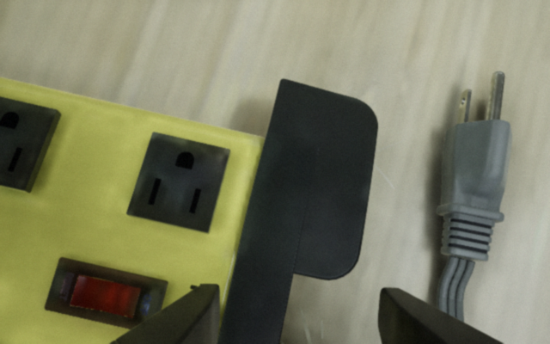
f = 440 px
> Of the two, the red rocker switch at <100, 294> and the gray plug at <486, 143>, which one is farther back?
the gray plug
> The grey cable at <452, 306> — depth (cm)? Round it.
16 centimeters
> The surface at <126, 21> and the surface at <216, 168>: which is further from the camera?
the surface at <126, 21>
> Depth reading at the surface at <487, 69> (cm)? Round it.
19 centimeters
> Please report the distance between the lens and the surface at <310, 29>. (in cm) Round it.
19 centimeters
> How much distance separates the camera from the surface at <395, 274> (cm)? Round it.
17 centimeters
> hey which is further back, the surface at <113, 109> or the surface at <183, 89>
the surface at <183, 89>
